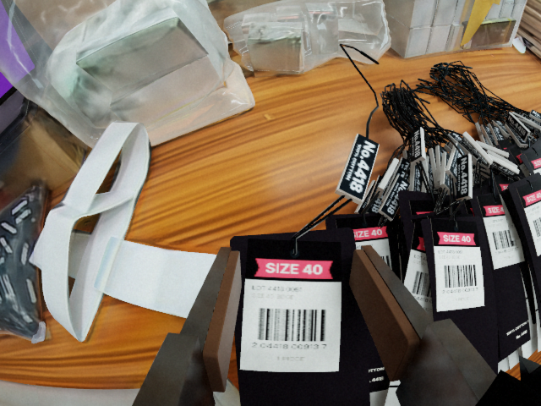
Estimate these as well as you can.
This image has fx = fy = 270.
What's the 3D distance the spot at column 117, row 362 to the white strap at pixel column 122, row 268, in centimeters? No need to be exact. Answer: It's about 8 cm.
Report the point-to-point distance between the spot at column 515, row 322 and the spot at column 199, row 279. Answer in centimeters. No need to be exact. Answer: Around 22 cm.
Checking: how far is the white strap at pixel column 122, row 268 from my camera right now, in centimeters? No need to be exact. Answer: Depth: 19 cm.
